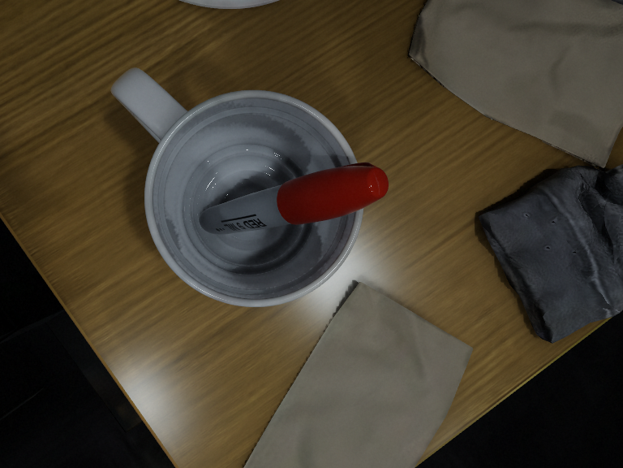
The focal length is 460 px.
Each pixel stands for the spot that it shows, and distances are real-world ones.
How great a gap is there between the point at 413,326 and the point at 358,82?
0.549 ft

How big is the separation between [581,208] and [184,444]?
0.966 feet

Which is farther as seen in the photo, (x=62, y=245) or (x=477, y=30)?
(x=477, y=30)

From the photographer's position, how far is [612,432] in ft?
4.061

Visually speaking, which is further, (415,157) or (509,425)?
(509,425)

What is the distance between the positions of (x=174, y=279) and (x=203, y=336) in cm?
4.1

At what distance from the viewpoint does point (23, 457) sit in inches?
38.74

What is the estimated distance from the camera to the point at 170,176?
201mm

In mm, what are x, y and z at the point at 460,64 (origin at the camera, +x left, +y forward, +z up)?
(-101, 321, 116)

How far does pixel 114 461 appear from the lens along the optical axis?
3.341 feet

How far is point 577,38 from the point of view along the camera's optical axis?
0.327m

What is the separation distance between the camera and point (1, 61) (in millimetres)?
271

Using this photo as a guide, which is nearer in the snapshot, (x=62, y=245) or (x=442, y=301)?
(x=62, y=245)

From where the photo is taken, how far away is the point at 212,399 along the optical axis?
292 millimetres

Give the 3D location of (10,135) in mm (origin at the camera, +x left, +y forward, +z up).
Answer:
(184, 271, 60)

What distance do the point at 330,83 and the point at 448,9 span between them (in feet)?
0.316

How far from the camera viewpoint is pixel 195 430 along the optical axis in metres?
0.290
